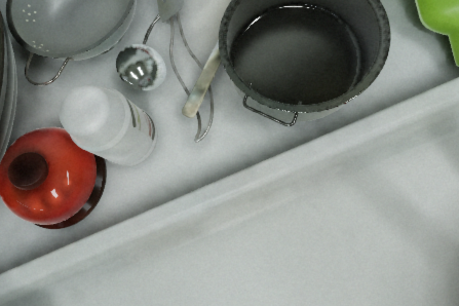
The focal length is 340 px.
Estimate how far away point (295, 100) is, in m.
0.228
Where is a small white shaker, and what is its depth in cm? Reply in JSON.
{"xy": [88, 106], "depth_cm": 17.9}
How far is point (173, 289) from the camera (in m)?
0.211
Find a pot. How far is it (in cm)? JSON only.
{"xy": [310, 25], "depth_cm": 23.9}
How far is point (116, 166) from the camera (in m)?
0.244
